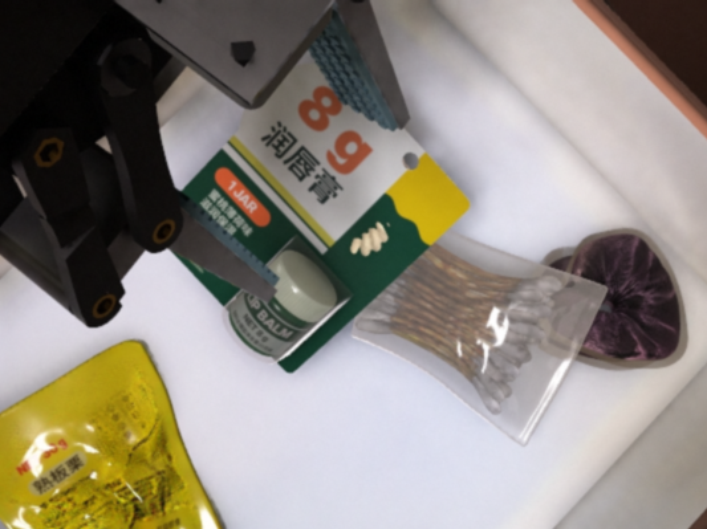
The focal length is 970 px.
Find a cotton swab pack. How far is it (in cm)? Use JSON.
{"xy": [487, 314], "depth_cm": 38.3}
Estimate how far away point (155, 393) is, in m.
0.407
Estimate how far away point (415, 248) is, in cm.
38.8
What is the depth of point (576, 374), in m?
0.430
